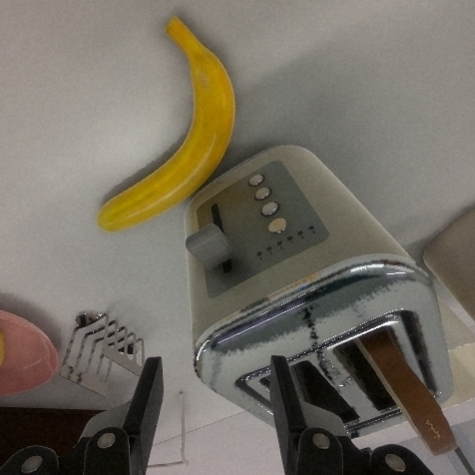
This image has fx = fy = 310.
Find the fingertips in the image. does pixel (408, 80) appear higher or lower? higher
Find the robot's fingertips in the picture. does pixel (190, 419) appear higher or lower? lower
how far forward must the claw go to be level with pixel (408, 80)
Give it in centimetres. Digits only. 19
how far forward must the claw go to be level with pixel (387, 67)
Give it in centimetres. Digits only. 18
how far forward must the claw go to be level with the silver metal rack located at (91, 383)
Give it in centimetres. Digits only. 22
